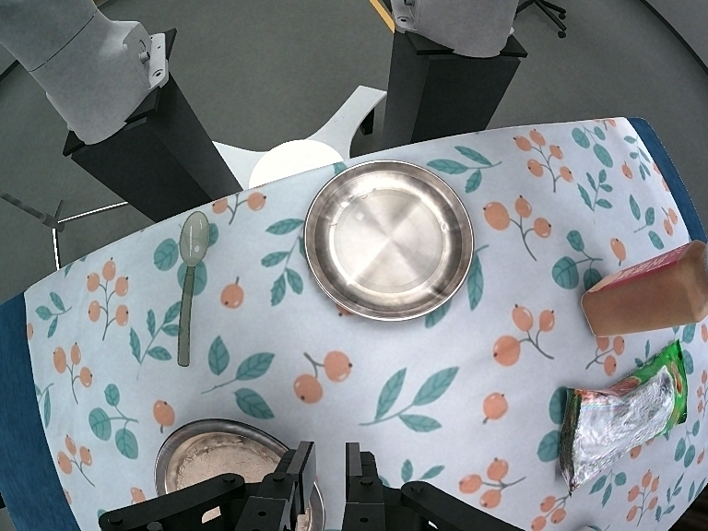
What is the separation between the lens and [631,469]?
19.5cm

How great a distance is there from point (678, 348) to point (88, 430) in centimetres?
65.0

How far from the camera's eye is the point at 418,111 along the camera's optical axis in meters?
0.421

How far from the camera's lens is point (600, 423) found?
0.616ft

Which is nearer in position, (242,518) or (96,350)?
(242,518)

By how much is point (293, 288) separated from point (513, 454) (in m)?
0.236

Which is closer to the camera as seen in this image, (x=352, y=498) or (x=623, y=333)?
(x=352, y=498)

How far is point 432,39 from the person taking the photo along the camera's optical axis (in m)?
0.321

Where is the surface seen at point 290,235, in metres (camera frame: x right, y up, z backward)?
(-0.053, 0.025, -0.261)

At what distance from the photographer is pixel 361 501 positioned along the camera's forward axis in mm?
86

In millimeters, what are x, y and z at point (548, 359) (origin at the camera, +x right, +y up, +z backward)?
(169, -82, -232)

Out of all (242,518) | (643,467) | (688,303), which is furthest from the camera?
(643,467)

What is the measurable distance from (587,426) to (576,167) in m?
0.267

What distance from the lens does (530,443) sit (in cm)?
21.3

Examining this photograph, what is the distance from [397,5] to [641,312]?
1.539ft

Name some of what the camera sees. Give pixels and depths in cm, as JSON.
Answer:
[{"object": "silver metal plate", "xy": [398, 265], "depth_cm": 25.2}, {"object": "brown drink bottle", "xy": [654, 283], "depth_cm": 15.1}, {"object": "metal bowl", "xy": [167, 469], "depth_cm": 17.6}]

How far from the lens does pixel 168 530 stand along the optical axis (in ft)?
0.201

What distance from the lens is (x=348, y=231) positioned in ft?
0.853
